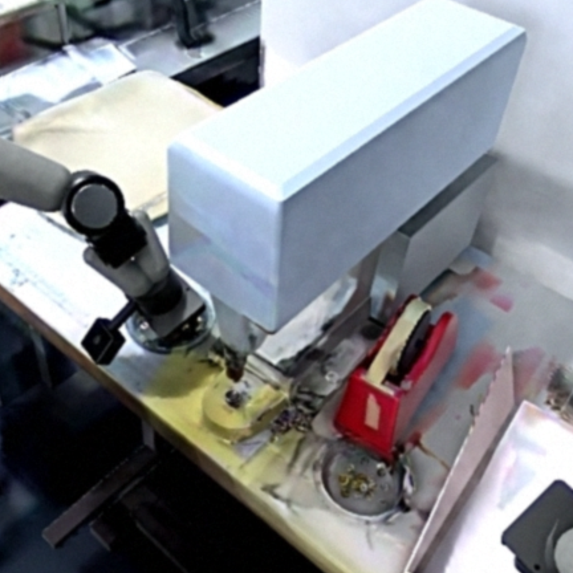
Input: At what distance from the camera does the pale pink shallow box near (500, 399) appear?
a) 867 millimetres
b) 1785 millimetres
c) 205 millimetres
d) 421 millimetres
Output: a
Input: Given the light grey press machine near (313, 272) and the red container near (407, 376), return the one closer to the camera.
a) the light grey press machine
b) the red container
Output: a
Input: I need to know: is point (571, 120) over 2000 millimetres from the camera?
a) Yes
b) No
Output: b
Input: distance from camera to point (60, 426)?
a) 908 millimetres
b) 5495 millimetres
c) 1654 millimetres
d) 3015 millimetres
Output: c
